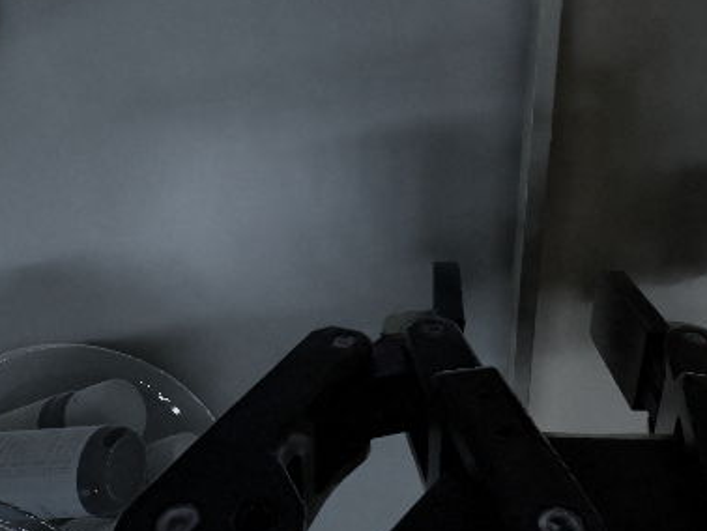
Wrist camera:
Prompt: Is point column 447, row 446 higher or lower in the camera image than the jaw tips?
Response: lower

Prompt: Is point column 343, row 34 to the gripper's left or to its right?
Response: left

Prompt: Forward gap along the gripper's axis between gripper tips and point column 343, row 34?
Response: 1.8 centimeters

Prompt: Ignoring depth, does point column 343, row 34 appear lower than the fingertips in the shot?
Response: no

